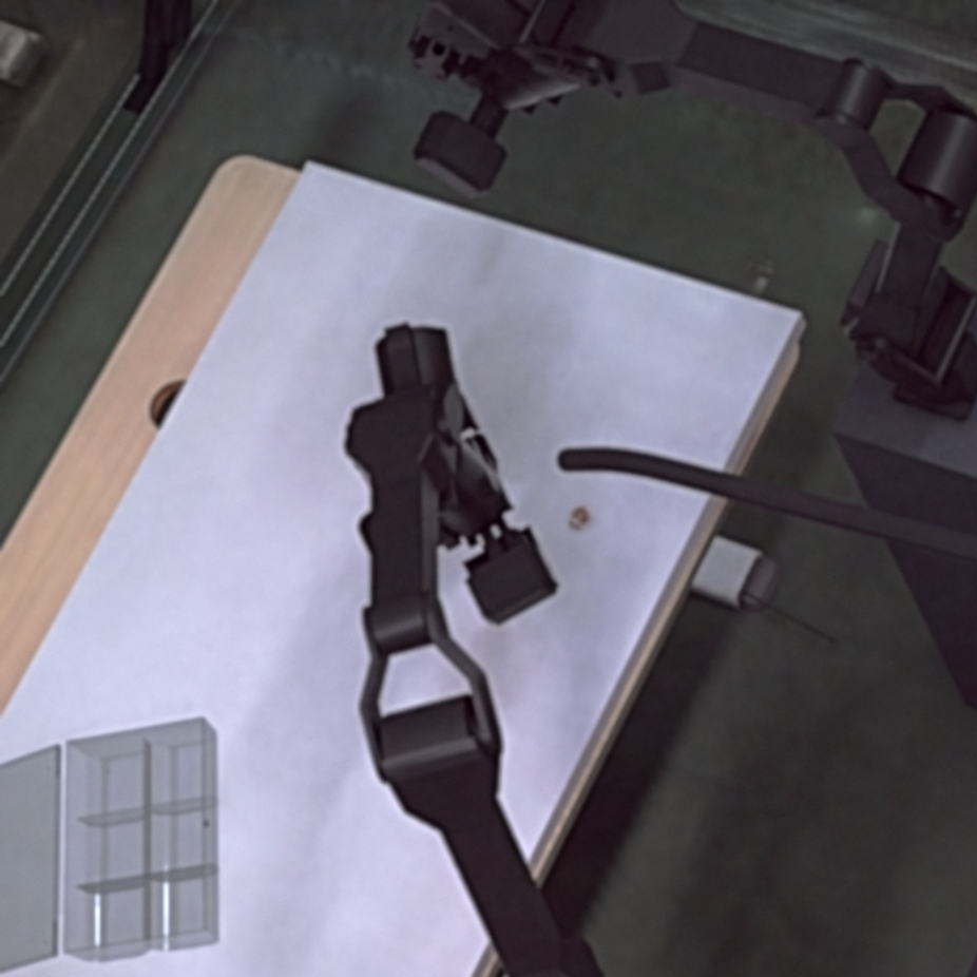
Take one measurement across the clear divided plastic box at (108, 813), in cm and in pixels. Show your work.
Real span ≈ 18.8 cm
Edges: (107, 733), (110, 961)
Span in the image = √((110 - 107)² + (961 - 733)²) = 228 px
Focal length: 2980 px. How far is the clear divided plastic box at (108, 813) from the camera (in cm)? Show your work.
Distance from the camera = focal length · real span / span in the image = 2980 · 18.8 / 228 = 245.7 cm
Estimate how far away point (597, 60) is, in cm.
205.3
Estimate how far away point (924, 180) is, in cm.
200.8
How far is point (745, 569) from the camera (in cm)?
303.6
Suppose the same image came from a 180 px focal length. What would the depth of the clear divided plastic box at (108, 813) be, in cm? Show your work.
Distance from the camera = focal length · real span / span in the image = 180 · 18.8 / 228 = 14.8 cm
